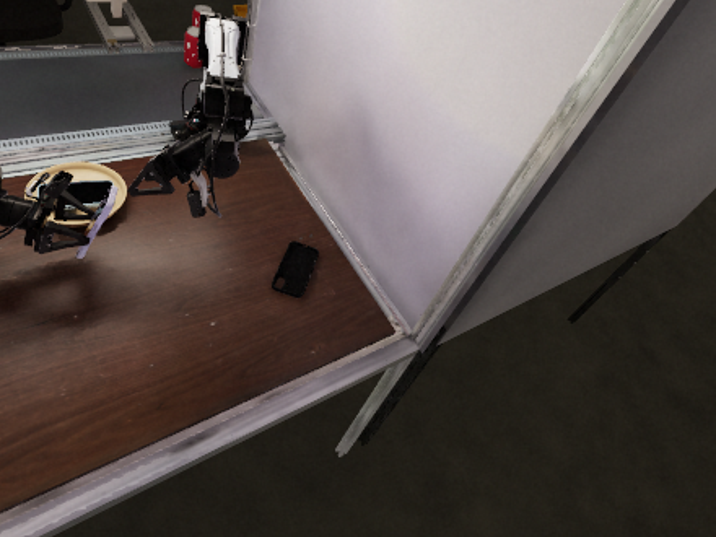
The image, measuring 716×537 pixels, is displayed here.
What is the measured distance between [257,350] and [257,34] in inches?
38.42

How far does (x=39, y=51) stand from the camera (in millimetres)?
1443

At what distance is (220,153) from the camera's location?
85.0cm

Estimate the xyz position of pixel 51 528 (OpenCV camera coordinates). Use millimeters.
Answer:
(-455, 380, 827)

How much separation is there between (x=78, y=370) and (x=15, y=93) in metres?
0.839

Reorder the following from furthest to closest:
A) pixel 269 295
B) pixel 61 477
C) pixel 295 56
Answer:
pixel 295 56, pixel 269 295, pixel 61 477

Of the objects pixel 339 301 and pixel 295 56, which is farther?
pixel 295 56

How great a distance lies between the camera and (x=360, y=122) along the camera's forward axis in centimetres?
118.4

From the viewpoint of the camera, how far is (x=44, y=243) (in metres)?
0.946

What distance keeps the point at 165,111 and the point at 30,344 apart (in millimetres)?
752

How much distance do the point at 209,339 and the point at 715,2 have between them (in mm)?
1017

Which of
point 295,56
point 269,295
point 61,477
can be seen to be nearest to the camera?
point 61,477

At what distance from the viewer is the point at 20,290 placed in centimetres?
100.9

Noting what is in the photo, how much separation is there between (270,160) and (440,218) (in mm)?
590

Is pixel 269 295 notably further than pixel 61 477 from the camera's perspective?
Yes

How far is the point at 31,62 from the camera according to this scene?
1.404 meters

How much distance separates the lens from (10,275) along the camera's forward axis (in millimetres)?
1022

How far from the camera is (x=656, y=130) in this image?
3.017 feet

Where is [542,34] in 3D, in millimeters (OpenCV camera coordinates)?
(287, -362, 734)

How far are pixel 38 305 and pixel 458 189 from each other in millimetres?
837

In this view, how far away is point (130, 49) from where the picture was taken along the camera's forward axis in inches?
61.47

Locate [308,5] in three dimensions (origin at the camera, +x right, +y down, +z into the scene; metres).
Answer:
(-0.122, -0.670, 1.218)

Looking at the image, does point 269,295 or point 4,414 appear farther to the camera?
point 269,295
